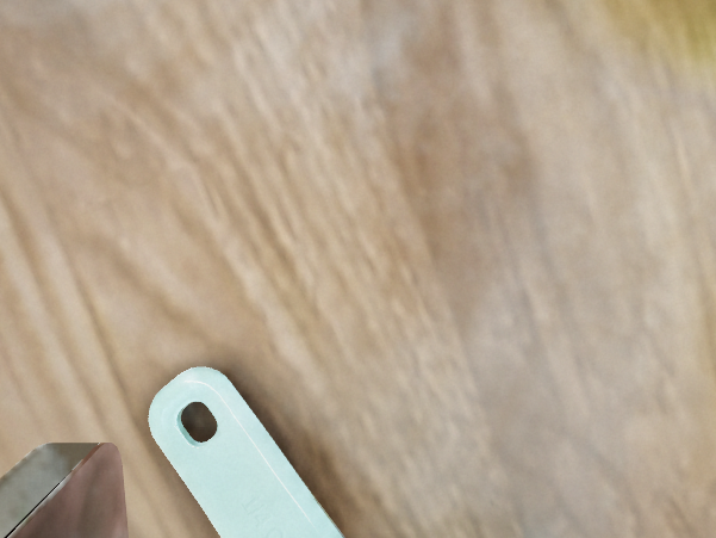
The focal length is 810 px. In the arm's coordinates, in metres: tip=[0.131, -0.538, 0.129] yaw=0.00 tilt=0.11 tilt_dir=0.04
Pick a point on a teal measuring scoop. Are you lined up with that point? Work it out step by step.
Teal measuring scoop: pixel (237, 501)
Spot straight below the gripper: (456, 251)
Error right in the image ~ -0.050 m
Error up in the image ~ -0.053 m
Image right, in the arm's axes = (cos(yaw), sin(yaw)) = (cos(0.00), sin(0.00)) = (1.000, 0.000)
Image up, in the arm's axes = (-sin(yaw), cos(yaw)) = (0.000, 1.000)
Move = error right * image right + error up * image up = -0.050 * (1.000, 0.000) + (-0.053) * (0.000, 1.000) = (-0.050, -0.053) m
Target = tip + move = (0.131, -0.538) + (-0.050, -0.053) = (0.081, -0.591) m
Distance to move = sqrt((-0.050)**2 + (-0.053)**2) = 0.073 m
Lined up (within 0.02 m)? 0.073 >= 0.02, so no
